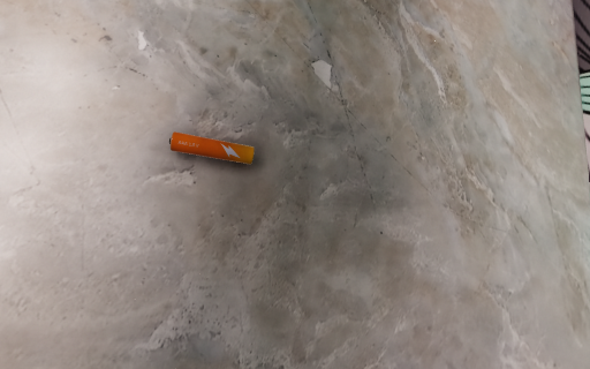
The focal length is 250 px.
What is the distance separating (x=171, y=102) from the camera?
14.2 cm

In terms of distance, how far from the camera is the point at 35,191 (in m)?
0.117

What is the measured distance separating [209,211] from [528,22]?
380 millimetres

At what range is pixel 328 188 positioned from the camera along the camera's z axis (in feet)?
0.541

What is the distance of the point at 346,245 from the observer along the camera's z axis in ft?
0.533

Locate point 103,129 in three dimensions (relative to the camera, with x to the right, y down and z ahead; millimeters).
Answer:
(-98, -28, 129)

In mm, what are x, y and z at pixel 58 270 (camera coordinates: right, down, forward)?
(-107, 39, 115)

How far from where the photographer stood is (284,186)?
0.155 m

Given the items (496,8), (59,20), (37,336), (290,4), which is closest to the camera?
(37,336)

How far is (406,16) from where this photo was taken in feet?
0.703

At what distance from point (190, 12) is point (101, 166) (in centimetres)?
10.5

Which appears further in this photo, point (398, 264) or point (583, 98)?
point (583, 98)

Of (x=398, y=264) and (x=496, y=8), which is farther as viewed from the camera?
(x=496, y=8)

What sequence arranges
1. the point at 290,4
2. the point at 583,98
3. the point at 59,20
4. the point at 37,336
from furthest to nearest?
the point at 583,98, the point at 290,4, the point at 59,20, the point at 37,336

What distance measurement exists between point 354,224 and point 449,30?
8.06 inches

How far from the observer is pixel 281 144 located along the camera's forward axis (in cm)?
15.9

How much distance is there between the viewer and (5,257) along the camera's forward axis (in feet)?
0.360

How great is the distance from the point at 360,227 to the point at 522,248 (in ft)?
0.520

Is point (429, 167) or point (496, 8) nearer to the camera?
point (429, 167)

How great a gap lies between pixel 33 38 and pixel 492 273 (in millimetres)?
327

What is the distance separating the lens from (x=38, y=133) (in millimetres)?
121

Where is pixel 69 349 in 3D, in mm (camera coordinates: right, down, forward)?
(-99, 73, 112)

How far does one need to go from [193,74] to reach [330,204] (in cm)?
11.4
